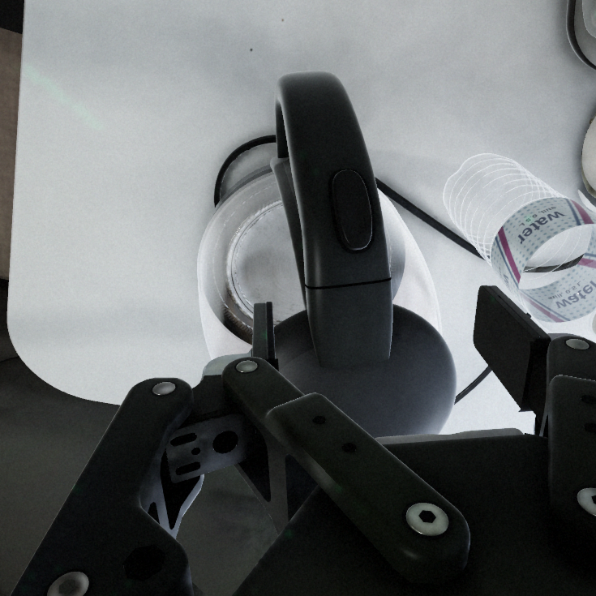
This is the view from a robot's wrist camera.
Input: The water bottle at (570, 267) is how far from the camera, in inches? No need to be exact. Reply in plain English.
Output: The water bottle at (570, 267) sits about 10 inches away.
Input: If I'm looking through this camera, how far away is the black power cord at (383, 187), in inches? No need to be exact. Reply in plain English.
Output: 15 inches, roughly.
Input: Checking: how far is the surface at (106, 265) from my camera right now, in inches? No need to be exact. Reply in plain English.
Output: About 16 inches from the camera.
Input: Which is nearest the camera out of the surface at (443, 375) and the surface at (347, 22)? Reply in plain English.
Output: Closer: the surface at (443, 375)
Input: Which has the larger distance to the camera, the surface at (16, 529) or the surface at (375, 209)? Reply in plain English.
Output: The surface at (16, 529) is farther.
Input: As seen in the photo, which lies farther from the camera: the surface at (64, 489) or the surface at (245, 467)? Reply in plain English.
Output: The farther one is the surface at (64, 489).
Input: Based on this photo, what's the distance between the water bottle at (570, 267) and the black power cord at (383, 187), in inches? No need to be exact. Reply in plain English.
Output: Roughly 6 inches.
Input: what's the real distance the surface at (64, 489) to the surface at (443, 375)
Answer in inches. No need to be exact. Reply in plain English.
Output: Best guess: 38 inches.
